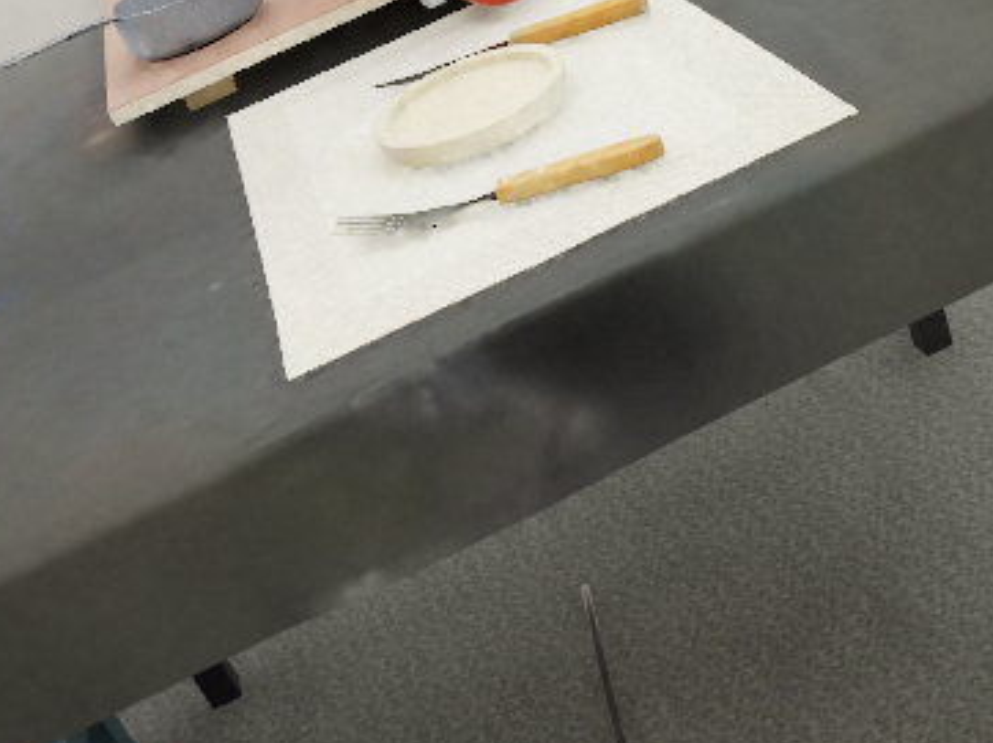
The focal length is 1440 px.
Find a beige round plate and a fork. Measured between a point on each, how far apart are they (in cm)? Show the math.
Beige round plate: pixel (437, 132), depth ~ 87.5 cm
Fork: pixel (588, 168), depth ~ 75.8 cm
Difference across the image ~ 9.3 cm
Depth difference = 87.5 - 75.8 = 11.7 cm
Straight-line distance = sqrt(difference across the image**2 + depth difference**2) = sqrt(9.3**2 + 11.7**2) = 14.9 cm
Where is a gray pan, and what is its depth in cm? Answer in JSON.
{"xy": [157, 17], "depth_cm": 109.4}
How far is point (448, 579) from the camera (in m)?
1.865
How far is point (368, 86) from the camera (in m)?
1.026
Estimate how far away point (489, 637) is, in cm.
174.4
